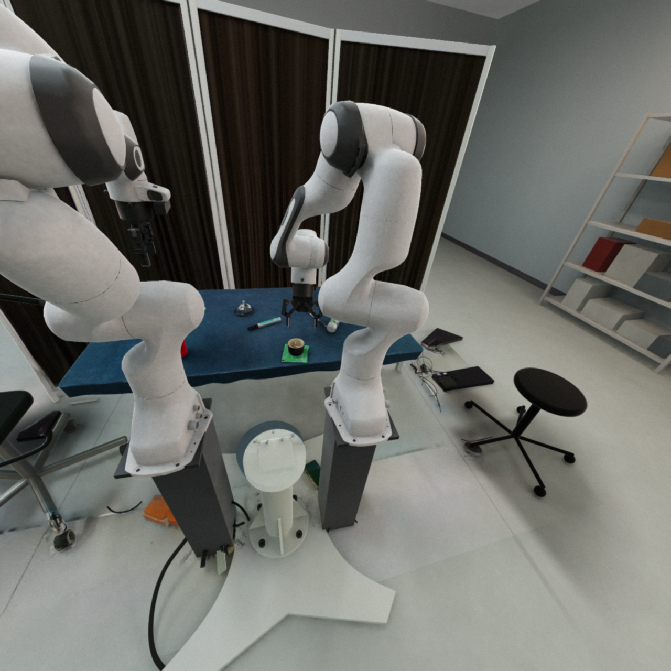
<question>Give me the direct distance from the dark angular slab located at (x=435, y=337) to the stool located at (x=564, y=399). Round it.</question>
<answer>120 centimetres</answer>
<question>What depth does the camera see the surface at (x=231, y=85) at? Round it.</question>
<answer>110 centimetres</answer>
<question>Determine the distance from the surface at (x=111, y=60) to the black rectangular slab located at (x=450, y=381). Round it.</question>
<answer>232 centimetres</answer>
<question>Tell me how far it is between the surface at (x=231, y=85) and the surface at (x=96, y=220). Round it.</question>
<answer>81 centimetres</answer>
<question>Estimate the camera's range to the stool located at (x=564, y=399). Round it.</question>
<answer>134 centimetres</answer>
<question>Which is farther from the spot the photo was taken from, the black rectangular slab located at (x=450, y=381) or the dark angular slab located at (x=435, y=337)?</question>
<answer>The dark angular slab</answer>
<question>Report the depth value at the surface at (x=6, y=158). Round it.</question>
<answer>25 centimetres</answer>
